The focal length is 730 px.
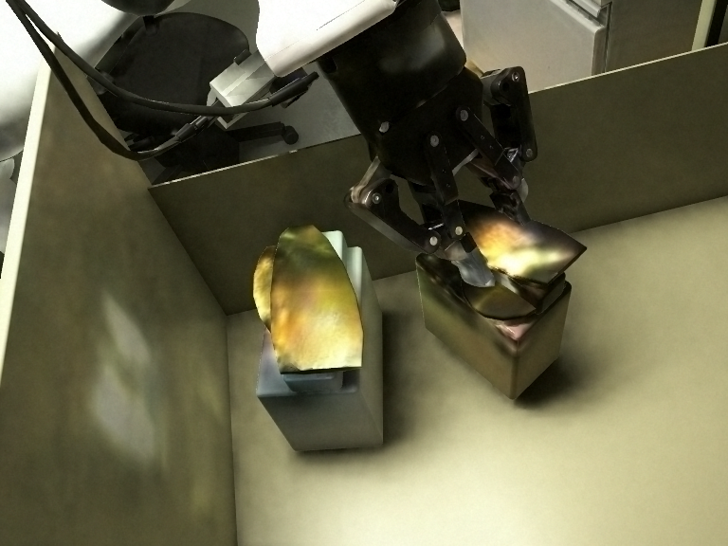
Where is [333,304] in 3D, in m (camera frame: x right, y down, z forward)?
(-0.020, 0.021, 0.478)

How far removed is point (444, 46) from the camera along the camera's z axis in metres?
0.39

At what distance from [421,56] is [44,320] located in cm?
22.7

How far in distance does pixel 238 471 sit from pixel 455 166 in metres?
0.29

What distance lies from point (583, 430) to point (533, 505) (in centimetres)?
6.8

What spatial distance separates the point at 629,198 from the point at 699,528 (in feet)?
0.87

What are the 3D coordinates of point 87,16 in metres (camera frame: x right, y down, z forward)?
(-0.205, -0.190, 0.539)

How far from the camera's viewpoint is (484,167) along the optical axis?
1.472 feet

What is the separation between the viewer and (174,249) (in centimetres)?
55.2

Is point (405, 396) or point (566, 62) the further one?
point (566, 62)

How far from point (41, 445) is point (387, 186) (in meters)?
0.22

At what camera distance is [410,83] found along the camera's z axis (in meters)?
0.38

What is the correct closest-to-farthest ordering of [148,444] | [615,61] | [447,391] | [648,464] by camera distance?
[148,444] < [648,464] < [447,391] < [615,61]

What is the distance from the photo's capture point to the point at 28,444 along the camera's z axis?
11.60 inches

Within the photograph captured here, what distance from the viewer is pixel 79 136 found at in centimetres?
42.3

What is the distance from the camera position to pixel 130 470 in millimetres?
383

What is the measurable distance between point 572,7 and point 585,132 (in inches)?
23.23

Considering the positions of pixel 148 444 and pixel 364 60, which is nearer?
pixel 364 60

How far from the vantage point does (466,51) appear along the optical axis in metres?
1.42

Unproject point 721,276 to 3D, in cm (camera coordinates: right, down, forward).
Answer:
(28.8, 0.3, 58.5)

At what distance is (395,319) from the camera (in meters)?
0.62

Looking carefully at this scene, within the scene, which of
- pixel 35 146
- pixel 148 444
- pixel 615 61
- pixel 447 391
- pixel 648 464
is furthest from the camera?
pixel 615 61
